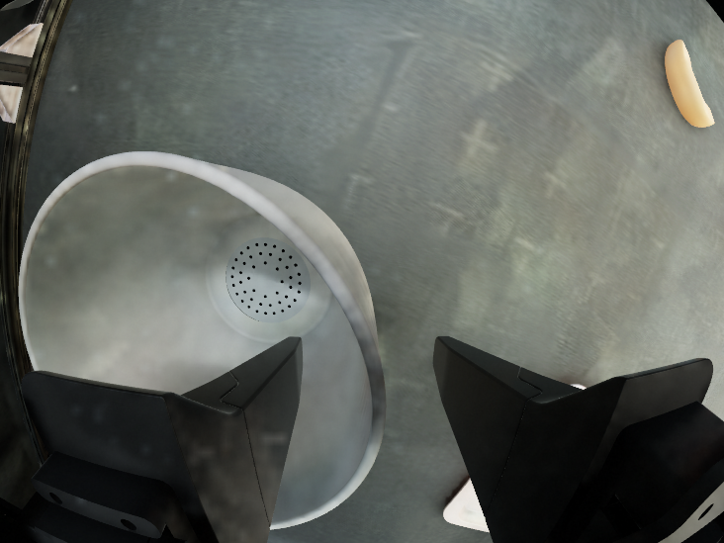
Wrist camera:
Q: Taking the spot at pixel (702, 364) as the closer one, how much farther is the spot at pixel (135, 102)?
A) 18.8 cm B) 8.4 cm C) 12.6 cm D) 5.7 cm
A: C)
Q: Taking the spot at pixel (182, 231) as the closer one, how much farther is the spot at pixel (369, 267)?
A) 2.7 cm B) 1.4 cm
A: A)
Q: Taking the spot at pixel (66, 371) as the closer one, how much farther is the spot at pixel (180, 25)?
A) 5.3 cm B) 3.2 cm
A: A)
